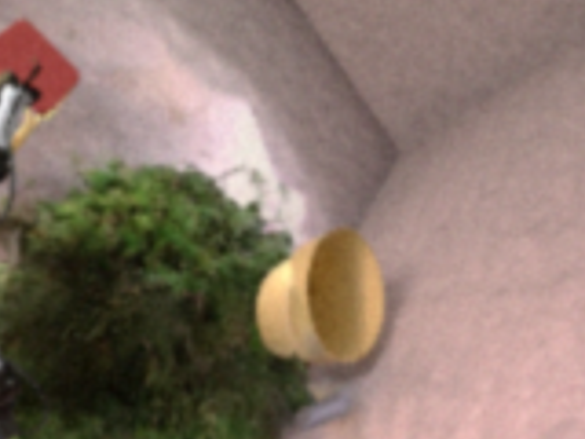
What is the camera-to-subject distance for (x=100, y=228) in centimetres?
216.5

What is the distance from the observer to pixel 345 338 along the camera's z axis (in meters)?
2.353

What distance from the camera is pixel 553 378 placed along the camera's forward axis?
5.214 feet

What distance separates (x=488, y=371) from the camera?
5.871 ft

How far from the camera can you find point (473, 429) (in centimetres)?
161.5

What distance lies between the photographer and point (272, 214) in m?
3.252

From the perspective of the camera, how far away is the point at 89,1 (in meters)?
2.930
